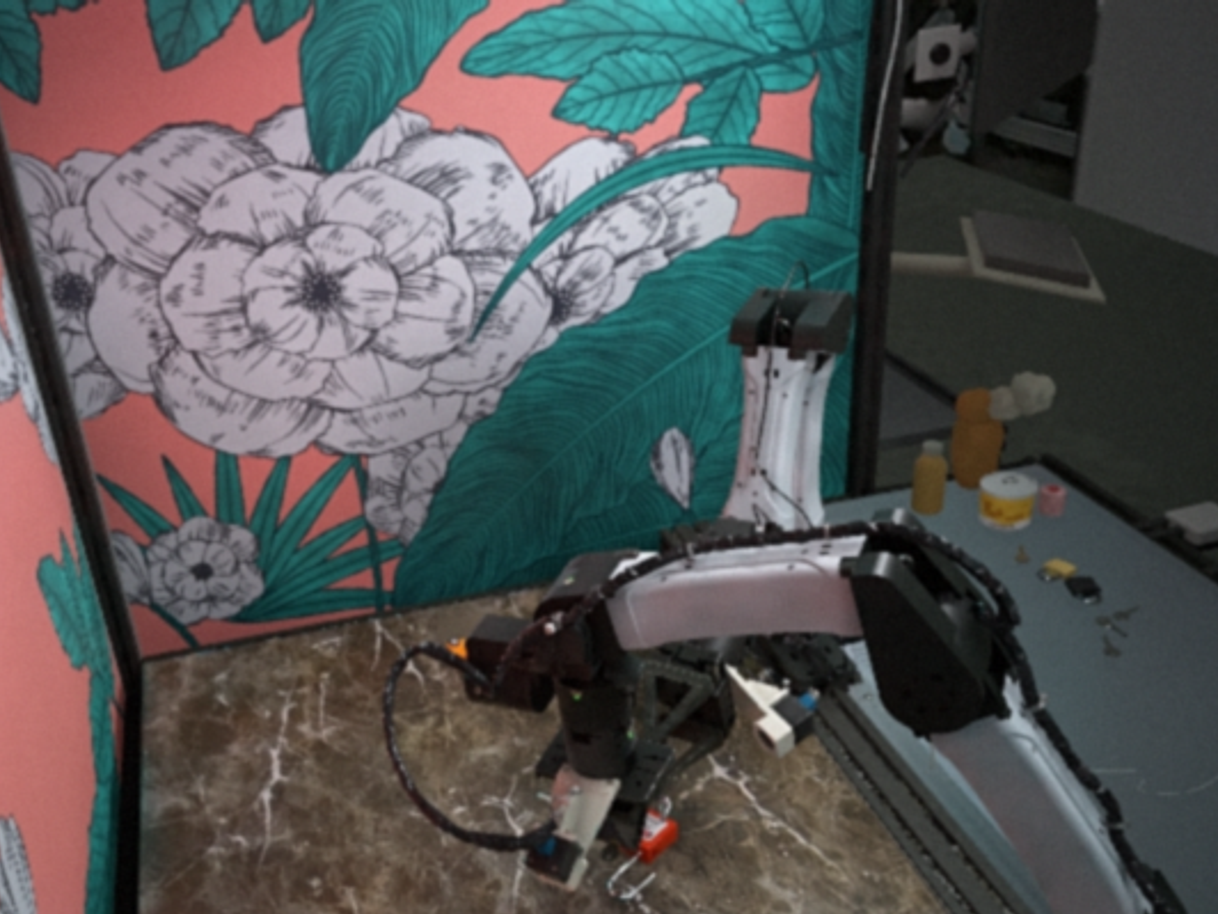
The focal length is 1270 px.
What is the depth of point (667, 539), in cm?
171.1
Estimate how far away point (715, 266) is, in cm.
157.3
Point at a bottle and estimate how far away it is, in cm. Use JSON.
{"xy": [930, 473], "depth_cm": 164.7}
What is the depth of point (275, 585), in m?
1.67
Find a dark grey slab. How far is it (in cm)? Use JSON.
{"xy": [1019, 257], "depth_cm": 140.6}
